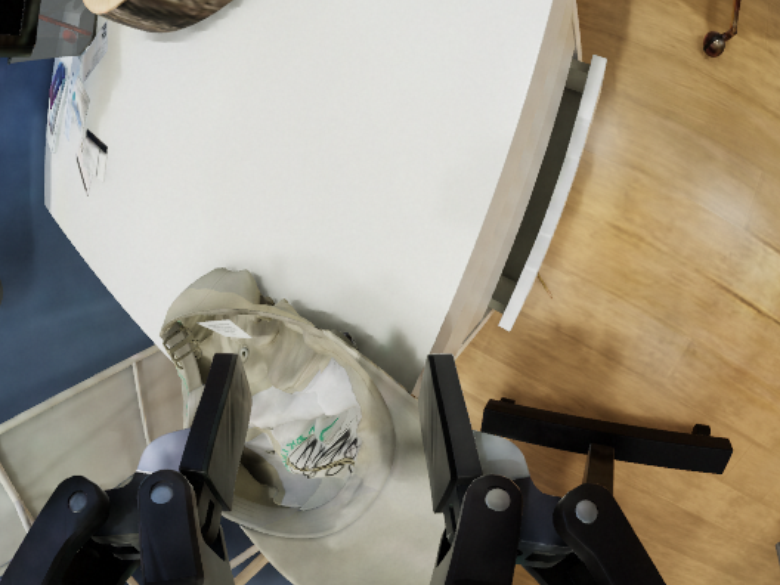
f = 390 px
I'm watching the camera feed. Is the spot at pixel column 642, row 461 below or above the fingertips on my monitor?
Below

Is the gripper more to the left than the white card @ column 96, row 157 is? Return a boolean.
False

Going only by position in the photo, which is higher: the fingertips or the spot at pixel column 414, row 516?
The fingertips

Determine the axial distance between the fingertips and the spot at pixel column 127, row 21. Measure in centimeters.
21.4 centimeters

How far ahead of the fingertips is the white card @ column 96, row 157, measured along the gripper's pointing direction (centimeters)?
32.0 centimeters

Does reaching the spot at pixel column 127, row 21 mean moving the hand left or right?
Left

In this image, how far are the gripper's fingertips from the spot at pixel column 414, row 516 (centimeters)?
14.4 centimeters

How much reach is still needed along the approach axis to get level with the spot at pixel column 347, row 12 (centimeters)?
14.7 centimeters

